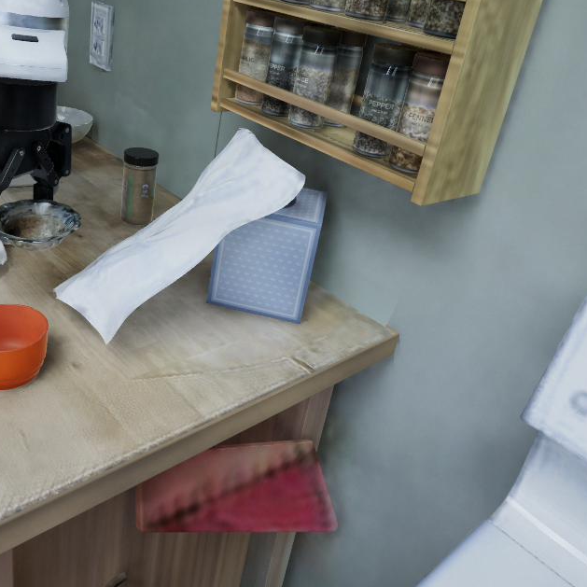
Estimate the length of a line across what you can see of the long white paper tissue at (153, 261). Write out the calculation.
Physical size ≈ 25.5 cm
Edges: (86, 319), (276, 155)
Size in pixels = √((276 - 86)² + (319 - 155)²) = 251 px
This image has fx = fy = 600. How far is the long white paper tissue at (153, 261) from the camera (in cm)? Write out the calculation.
Depth = focal length · physical size / size in pixels = 600 · 25.5 / 251 = 61.0 cm
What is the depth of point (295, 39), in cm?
65.7
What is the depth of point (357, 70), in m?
0.667
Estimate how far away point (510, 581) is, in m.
0.430
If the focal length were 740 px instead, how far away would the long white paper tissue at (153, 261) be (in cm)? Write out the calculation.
Depth = focal length · physical size / size in pixels = 740 · 25.5 / 251 = 75.2 cm
